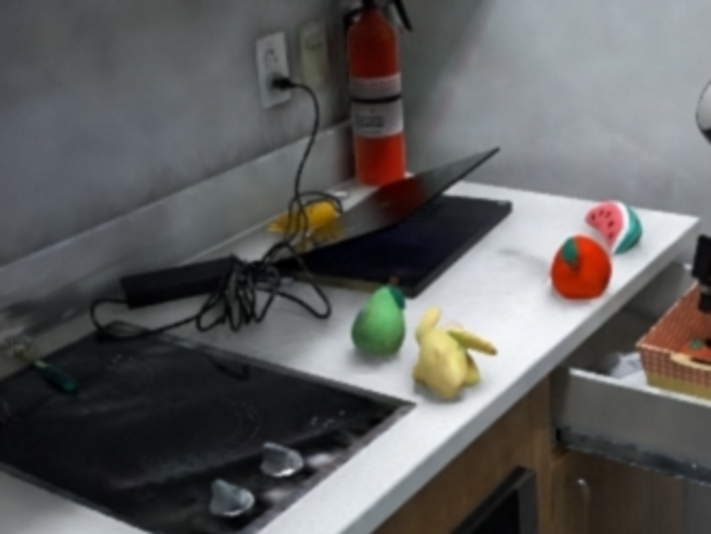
Query: I'd like the distance from the camera to the black open laptop at (347, 257).
Result: About 5.5 feet
Query: From where this photo was taken, how far away is the black power brick at (177, 285)?
Result: About 5.4 feet
Query: Which object lies further away from the lens, pixel (522, 392) or the red fire extinguisher at (363, 59)?
Result: The red fire extinguisher at (363, 59)
Query: I'd like the distance from the camera to pixel (408, 130).
Result: About 7.0 feet
Query: How far from pixel (408, 130) is the black open laptop at (347, 257)?
Result: About 1.7 feet
